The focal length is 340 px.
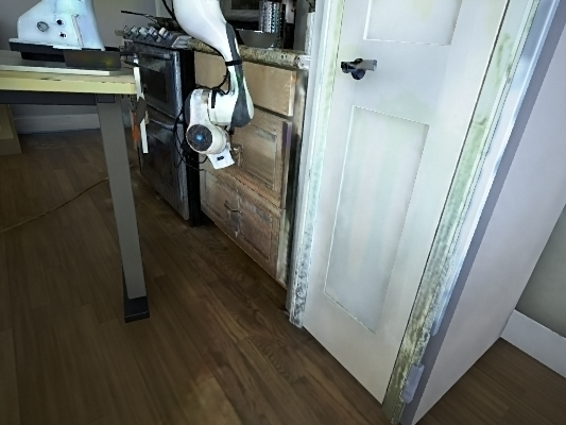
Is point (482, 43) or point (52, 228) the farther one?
point (52, 228)

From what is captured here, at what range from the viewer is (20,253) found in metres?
1.55

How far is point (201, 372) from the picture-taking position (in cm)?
106.1

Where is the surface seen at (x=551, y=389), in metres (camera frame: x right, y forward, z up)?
(0.888, 1.057, -0.584)

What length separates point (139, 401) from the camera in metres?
0.97

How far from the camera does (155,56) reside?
149.1cm

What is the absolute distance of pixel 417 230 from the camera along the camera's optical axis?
0.75m

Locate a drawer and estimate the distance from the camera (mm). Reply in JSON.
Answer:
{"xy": [218, 191], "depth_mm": 1567}

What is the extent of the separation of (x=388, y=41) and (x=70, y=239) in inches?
64.59

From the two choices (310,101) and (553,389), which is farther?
(553,389)

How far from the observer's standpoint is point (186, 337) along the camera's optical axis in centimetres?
118.1

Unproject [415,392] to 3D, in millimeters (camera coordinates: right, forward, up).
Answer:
(352, 870, -476)

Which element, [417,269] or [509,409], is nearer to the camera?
[417,269]

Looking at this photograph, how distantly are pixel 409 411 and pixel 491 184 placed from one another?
670 mm

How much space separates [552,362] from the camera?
112.3 cm

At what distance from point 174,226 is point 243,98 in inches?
43.63

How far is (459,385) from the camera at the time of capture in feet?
3.47

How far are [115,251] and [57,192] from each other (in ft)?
2.69
